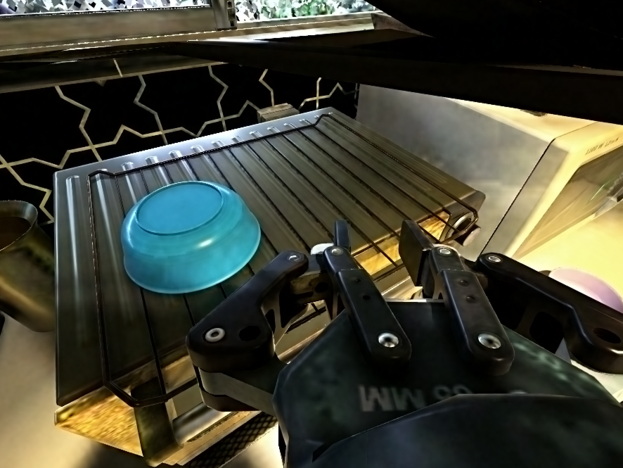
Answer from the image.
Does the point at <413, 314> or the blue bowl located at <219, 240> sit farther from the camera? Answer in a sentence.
That would be the blue bowl located at <219, 240>.
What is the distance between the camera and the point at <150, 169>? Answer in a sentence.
I'd estimate 360 millimetres.
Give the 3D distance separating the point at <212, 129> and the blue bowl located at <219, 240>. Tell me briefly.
approx 413 millimetres
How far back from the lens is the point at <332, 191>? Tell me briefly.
Maybe 326 millimetres.
